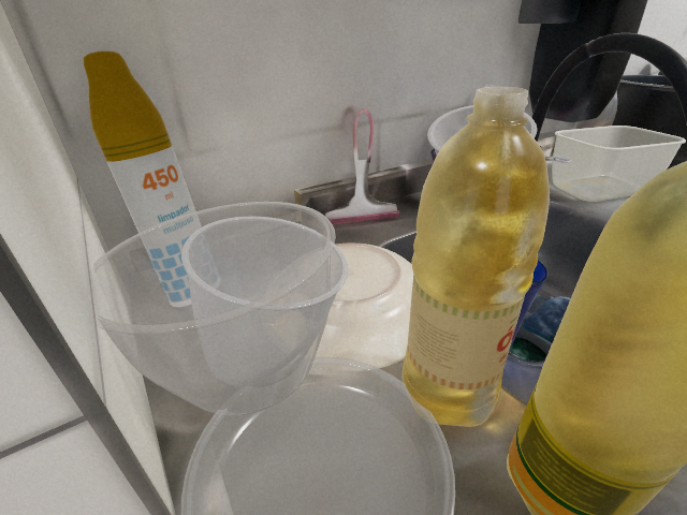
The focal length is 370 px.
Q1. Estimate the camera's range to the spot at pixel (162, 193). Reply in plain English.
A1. Roughly 0.374 metres.

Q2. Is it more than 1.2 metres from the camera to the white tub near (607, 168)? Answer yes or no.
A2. no

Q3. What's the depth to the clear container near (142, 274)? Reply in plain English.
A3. It's about 0.336 metres away.

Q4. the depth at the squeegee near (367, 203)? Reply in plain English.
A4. 0.573 metres.

